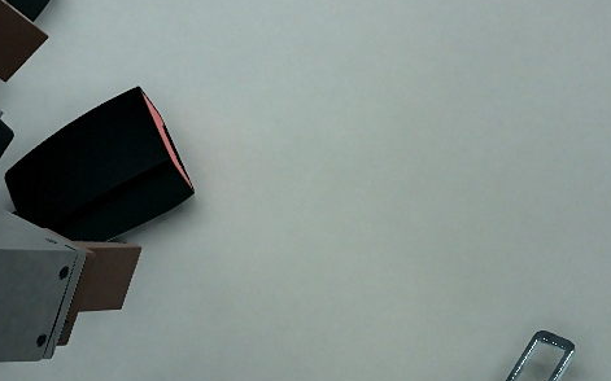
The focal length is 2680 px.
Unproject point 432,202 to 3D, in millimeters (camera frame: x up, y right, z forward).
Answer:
(-5, 54, 1133)

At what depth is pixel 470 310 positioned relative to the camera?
3.609ft

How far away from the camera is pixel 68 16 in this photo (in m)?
1.248

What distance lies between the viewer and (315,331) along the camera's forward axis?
3.663ft

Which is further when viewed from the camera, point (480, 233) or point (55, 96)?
point (55, 96)

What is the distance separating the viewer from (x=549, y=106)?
1142mm

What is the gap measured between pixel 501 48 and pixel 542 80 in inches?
1.07

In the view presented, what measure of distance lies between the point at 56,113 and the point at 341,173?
146 millimetres

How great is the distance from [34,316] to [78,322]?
186 mm

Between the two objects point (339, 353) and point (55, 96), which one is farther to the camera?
point (55, 96)

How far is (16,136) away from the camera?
121.9 centimetres

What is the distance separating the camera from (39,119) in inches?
48.03

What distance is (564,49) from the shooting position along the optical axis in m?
1.156

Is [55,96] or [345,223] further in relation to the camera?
[55,96]

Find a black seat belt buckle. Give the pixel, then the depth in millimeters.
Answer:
[123, 169], 1149 millimeters

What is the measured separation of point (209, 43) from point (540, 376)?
0.794ft

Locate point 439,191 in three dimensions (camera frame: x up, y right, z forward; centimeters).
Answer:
(0.0, 5.7, 113.6)

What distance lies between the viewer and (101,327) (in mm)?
1149
